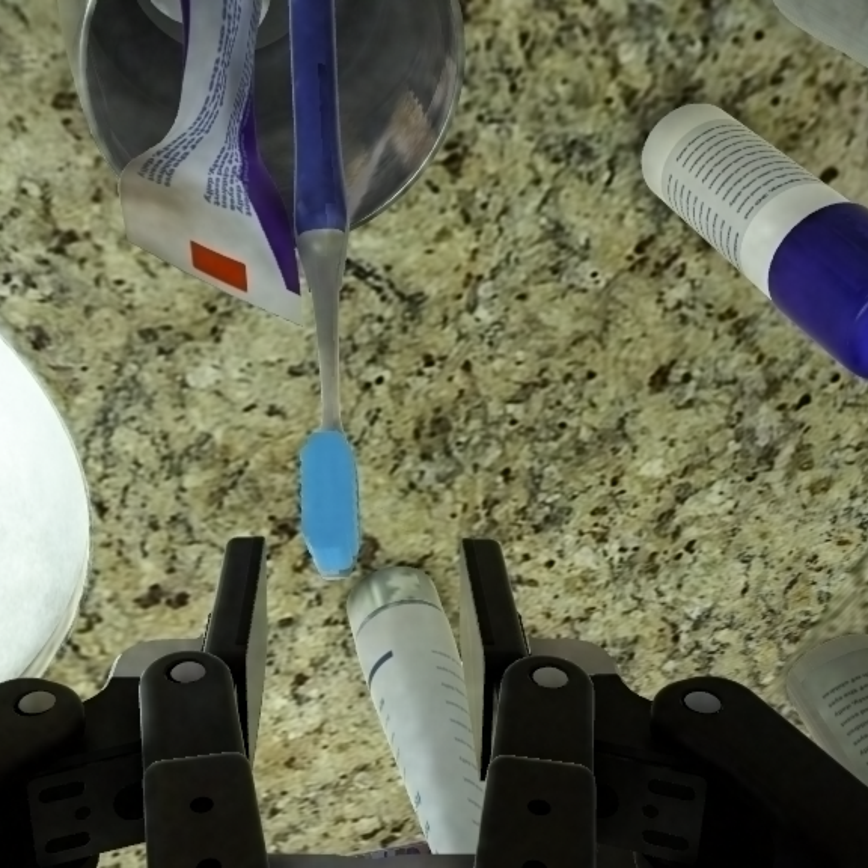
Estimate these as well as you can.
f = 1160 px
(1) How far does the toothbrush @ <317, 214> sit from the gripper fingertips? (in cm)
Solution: 8.9 cm
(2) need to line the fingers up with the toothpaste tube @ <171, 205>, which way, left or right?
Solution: left
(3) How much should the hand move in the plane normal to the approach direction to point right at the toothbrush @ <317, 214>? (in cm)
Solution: left by 1.0 cm, up by 4.7 cm
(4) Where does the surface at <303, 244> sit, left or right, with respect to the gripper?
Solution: left
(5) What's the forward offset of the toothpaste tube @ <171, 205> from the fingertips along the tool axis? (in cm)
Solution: 6.1 cm
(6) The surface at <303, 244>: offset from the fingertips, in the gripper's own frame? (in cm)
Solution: left by 1.3 cm, up by 4.1 cm, forward by 7.3 cm
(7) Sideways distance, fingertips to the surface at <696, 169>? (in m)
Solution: right by 0.102 m
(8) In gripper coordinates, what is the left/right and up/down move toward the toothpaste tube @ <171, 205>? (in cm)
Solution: left by 3.9 cm, up by 5.2 cm
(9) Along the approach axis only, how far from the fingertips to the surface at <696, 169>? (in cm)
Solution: 18.5 cm
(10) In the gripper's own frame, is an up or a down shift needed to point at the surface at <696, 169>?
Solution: up
